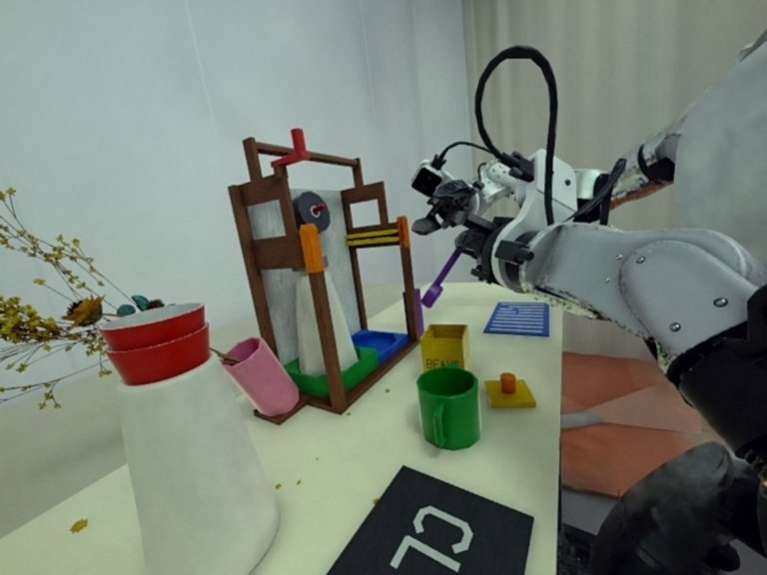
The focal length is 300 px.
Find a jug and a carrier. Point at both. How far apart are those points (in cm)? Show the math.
Jug: at (454, 409), depth ≈ 26.7 cm
Carrier: at (271, 212), depth ≈ 40.7 cm
Offset in the image plane ≈ 30.2 cm
Depth offset = 40.7 − 26.7 = 14.0 cm
Total distance = √(offset in the image plane² + depth offset²) = √(30.2² + 14.0²) = 33.3 cm
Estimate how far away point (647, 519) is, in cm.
37.6
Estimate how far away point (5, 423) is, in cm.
43.4
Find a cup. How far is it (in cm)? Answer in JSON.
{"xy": [153, 371], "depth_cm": 17.0}
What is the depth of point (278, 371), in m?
0.345
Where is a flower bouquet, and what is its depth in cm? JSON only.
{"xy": [84, 308], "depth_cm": 25.2}
